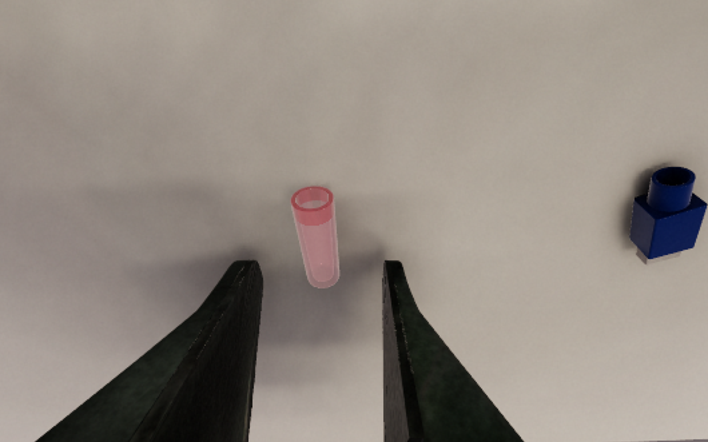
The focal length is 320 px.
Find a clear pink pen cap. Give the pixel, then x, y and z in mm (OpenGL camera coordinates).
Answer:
[318, 237], at (-11, -5, -103)

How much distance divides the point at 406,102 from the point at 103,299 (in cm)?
15.9

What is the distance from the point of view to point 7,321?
161 millimetres

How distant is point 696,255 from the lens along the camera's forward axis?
12.8 centimetres

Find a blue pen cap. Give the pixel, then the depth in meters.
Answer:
[667,202], 0.097 meters

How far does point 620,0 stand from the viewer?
0.072 m

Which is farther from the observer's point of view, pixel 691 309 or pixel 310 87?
pixel 691 309

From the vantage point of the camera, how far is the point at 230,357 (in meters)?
0.093

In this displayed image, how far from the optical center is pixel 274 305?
151 millimetres

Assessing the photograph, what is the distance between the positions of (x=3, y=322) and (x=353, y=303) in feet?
0.572

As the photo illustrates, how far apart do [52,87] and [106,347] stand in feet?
0.500

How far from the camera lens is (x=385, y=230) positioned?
119 mm

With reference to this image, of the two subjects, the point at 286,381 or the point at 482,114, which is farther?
the point at 286,381

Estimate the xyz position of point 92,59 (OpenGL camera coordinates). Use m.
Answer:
(-0.064, 0.040, -0.082)

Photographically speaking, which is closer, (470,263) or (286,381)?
(470,263)

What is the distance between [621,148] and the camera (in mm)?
96

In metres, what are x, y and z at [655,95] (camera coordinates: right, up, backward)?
(0.082, 0.034, -0.086)

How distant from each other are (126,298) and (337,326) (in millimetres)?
99

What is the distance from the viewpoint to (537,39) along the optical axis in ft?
0.254
